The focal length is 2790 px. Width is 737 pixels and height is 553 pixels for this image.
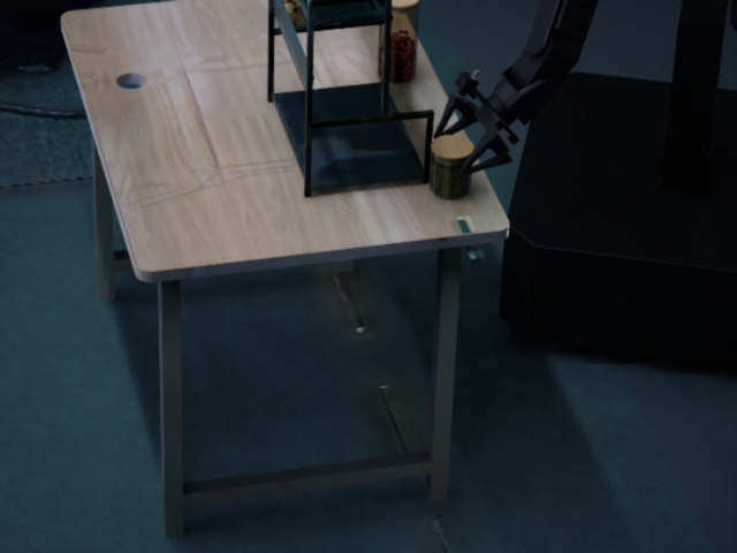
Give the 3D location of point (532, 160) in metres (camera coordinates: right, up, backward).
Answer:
(0.304, 0.214, -5.156)

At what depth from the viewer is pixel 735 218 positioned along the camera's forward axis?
197.73 inches

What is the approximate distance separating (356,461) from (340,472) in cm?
4.1

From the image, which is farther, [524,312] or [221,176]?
[524,312]

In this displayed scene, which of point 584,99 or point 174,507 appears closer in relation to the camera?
point 174,507

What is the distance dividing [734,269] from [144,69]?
3.572 feet

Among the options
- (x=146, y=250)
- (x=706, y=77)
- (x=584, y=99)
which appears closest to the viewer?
(x=146, y=250)

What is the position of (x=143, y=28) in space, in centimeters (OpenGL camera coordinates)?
(-39.1, 43.1, -484.5)

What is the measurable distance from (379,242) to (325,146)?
10.45 inches

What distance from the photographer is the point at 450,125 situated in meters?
4.62

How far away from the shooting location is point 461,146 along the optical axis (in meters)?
4.41

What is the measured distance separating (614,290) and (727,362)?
0.813 feet

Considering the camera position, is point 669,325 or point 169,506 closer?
point 169,506

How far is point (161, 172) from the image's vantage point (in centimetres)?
448.1

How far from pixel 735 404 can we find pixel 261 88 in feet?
3.40

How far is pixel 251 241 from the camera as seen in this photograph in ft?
14.21

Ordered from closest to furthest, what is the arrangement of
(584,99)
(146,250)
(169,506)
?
(146,250)
(169,506)
(584,99)

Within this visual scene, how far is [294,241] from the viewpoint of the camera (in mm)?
4335

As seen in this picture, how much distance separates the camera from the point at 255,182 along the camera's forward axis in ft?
14.65

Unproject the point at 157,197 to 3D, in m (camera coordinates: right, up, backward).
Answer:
(-0.335, 0.125, -4.422)

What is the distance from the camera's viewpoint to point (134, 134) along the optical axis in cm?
457.0

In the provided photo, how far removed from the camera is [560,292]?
196.09 inches

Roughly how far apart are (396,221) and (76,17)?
32.24 inches
